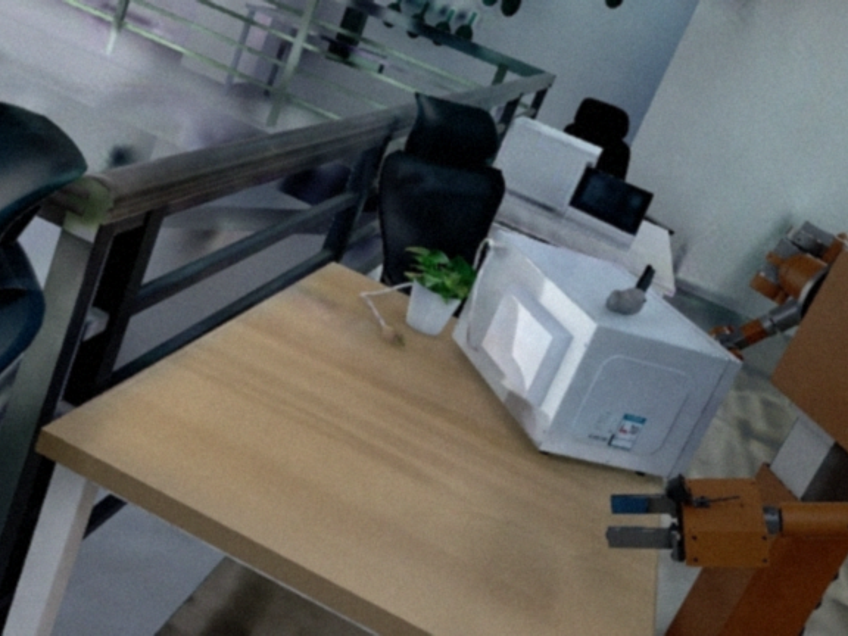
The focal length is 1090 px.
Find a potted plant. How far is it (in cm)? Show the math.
Pixel: (430, 308)
Opposite edges: (440, 252), (440, 331)
Apparent size = 331 − 252 = 79 px
True size ≈ 16.7 cm
Depth = focal length × true size ÷ apparent size = 1090 × 16.7 ÷ 79 = 230.4 cm
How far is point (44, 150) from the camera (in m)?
1.361
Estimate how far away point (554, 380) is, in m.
1.877
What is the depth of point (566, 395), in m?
1.838
